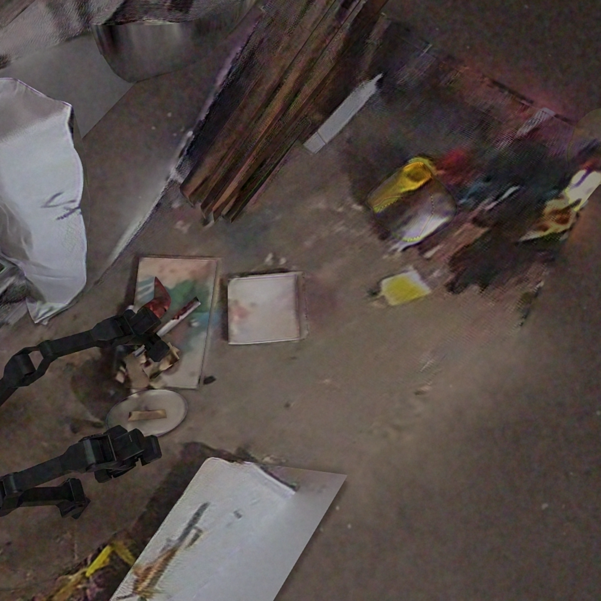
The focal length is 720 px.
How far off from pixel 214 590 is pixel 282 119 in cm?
158.8

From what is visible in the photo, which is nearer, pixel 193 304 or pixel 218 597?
pixel 218 597

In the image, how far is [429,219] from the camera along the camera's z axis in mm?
2498

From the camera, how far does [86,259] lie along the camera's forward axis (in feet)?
7.406

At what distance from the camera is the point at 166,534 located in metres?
2.016

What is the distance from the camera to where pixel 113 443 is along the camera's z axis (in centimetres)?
173.7

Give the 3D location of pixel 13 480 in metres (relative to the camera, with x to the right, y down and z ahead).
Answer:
(-0.666, 0.417, 1.676)

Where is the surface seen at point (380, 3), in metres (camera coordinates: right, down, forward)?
(0.316, -1.179, 2.873)

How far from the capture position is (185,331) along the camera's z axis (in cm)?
231.4

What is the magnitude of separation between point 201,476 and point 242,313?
53.9cm

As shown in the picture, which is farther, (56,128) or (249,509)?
(249,509)

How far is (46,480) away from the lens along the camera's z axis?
1.694m

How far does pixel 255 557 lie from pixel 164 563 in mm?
248

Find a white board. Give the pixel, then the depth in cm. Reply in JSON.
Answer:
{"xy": [230, 510], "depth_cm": 205.3}

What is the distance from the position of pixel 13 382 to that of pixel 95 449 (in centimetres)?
38.4

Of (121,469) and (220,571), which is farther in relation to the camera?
(220,571)

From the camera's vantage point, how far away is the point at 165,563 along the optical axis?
1985mm

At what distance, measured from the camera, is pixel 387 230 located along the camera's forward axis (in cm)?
249.4
